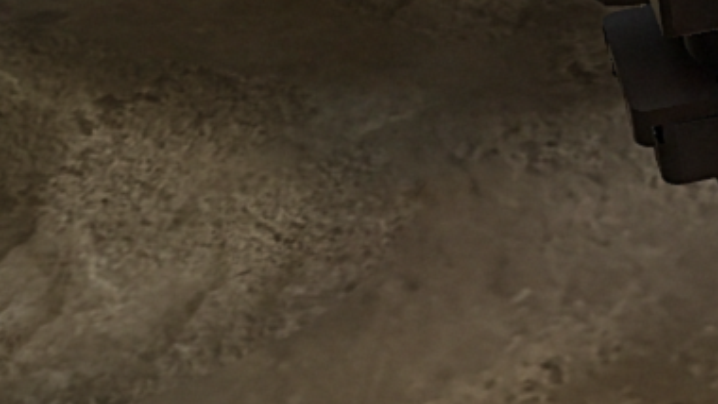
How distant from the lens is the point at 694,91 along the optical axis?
23.84 inches

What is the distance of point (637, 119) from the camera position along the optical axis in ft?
1.986

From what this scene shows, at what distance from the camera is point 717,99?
600 mm

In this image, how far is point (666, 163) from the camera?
613 mm

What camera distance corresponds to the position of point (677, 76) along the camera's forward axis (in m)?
0.615

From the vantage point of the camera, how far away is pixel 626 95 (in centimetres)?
61.1

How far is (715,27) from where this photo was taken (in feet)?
1.941

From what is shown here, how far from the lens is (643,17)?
649 millimetres

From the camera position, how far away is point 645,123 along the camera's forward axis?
605 millimetres
